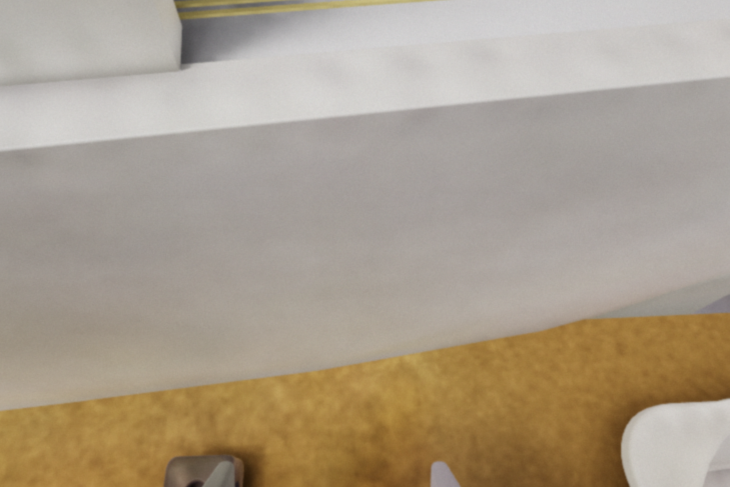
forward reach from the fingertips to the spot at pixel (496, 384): 146 millimetres
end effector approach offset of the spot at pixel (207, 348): 76 millimetres
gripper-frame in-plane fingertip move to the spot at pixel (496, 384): 102 millimetres to the right; 29 millimetres down
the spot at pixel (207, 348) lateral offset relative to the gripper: 63 millimetres to the left
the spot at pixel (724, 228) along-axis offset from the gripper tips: 42 millimetres
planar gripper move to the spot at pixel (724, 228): 155 millimetres to the right; 81 millimetres up
